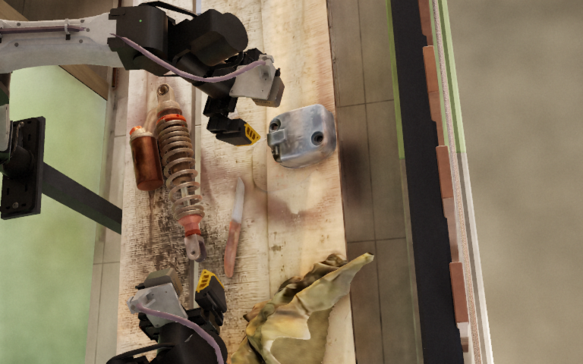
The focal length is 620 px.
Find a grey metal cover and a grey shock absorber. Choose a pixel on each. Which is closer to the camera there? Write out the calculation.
Grey metal cover: at (302, 144), depth ≈ 104.0 cm
Grey shock absorber: at (159, 120), depth ≈ 115.0 cm
Depths: 104.0 < 115.0
Answer: grey metal cover
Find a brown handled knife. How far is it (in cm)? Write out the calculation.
Location: (230, 245)
Edge pixels: (226, 276), (242, 181)
Apparent span = √((242 - 226)² + (276 - 181)²) = 96 px
Physical span ≈ 17.4 cm
Distance from the camera = focal length · physical span / apparent span = 620 · 17.4 / 96 = 112.4 cm
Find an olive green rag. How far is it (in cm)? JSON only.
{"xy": [291, 338], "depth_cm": 92.7}
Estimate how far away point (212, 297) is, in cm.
90.9
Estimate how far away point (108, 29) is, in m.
0.833
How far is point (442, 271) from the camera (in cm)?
55.1
